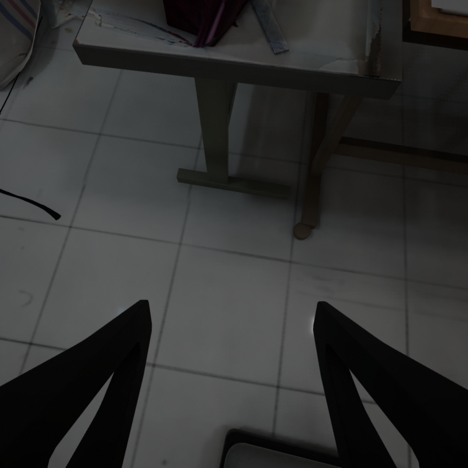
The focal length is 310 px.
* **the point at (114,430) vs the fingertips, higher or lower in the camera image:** lower
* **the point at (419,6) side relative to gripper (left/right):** right
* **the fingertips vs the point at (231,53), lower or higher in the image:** lower
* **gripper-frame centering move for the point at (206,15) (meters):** 0.034 to the left / 0.145 up
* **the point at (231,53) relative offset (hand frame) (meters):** 0.002 to the left / 0.102 up / 0.436 forward
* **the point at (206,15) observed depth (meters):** 0.412
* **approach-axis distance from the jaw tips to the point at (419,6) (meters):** 0.339
